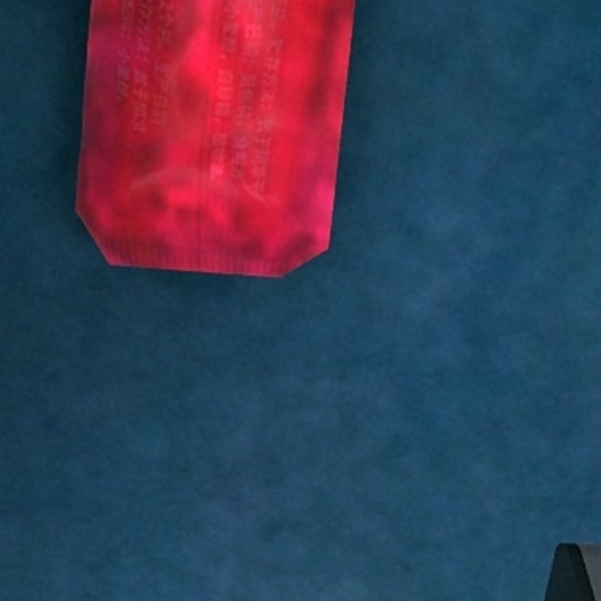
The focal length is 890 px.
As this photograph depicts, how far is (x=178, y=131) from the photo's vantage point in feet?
0.567

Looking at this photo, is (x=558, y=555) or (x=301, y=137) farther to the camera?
(x=301, y=137)

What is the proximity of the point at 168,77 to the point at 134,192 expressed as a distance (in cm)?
2.6

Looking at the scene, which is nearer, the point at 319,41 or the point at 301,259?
the point at 319,41

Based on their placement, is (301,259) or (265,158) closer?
(265,158)

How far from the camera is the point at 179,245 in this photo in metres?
0.196

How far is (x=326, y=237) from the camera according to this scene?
0.201 meters

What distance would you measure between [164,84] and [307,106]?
0.096 feet

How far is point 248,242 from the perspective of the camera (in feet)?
0.633

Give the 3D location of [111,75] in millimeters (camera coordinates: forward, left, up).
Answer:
(177, 37, 44)

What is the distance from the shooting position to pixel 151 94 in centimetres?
17.0

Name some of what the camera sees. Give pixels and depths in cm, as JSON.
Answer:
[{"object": "red long snack packet", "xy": [165, 55], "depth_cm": 16.6}]

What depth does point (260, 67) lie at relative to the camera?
0.169 meters

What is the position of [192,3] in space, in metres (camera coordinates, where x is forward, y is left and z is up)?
(0.162, 0.019, 0.053)

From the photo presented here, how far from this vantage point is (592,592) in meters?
0.102

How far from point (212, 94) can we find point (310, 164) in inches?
1.08

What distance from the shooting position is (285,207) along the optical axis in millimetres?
186
